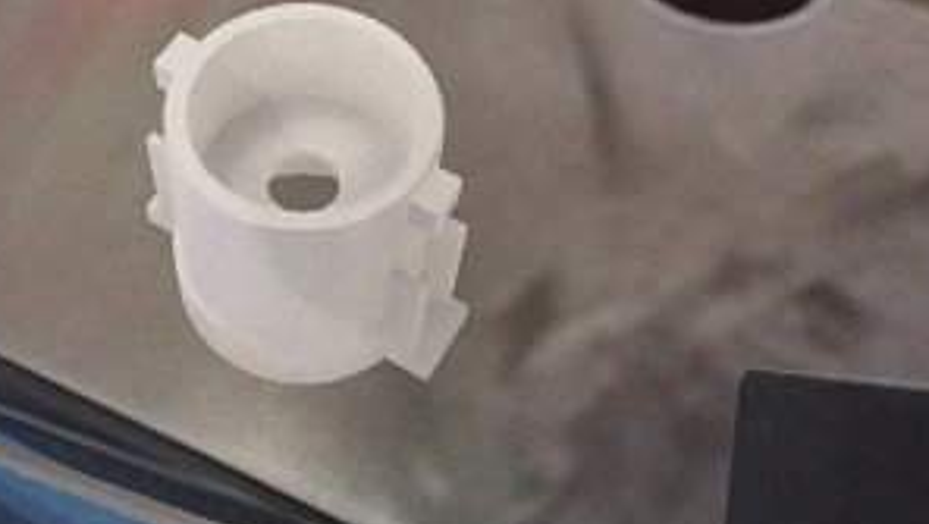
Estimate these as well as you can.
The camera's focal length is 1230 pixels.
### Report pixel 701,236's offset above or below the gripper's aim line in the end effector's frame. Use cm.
down by 1.6

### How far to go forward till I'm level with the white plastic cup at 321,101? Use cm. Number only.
8.9

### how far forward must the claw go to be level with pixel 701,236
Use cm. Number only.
10.2

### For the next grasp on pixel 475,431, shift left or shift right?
right

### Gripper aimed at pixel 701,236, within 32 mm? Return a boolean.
false

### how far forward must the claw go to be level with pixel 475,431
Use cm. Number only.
7.9

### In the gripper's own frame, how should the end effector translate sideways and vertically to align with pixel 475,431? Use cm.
right by 2.4, down by 3.8

